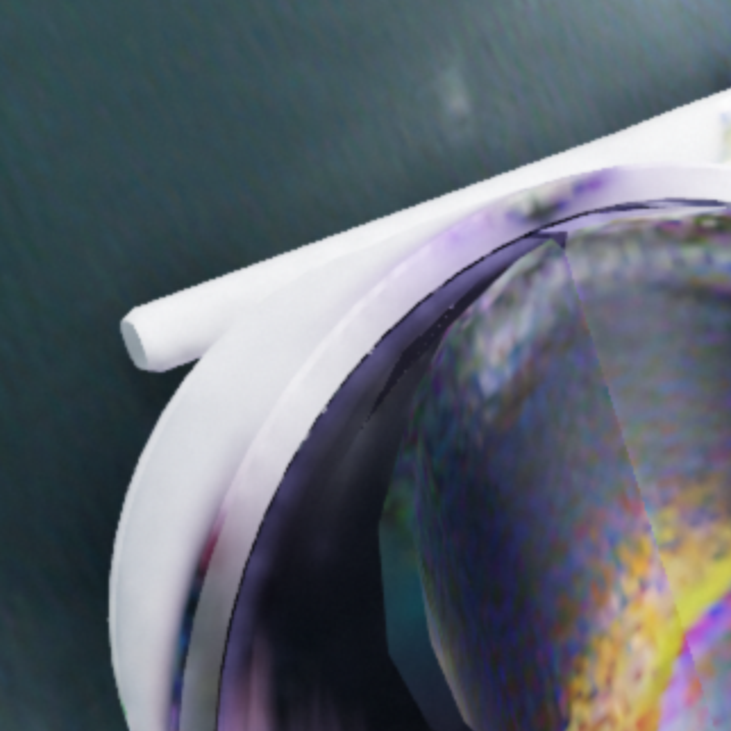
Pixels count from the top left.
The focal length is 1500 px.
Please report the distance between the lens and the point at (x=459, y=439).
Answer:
approx. 13.8 centimetres
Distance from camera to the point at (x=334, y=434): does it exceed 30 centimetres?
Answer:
no
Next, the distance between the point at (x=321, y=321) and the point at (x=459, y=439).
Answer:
approx. 2.1 centimetres
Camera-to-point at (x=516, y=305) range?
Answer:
approx. 14.5 centimetres
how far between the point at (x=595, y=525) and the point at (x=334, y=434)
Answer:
approx. 2.9 centimetres
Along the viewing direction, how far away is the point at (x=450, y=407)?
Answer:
approx. 13.7 centimetres
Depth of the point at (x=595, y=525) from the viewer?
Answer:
approx. 15.0 centimetres
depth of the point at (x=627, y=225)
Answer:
approx. 14.9 centimetres
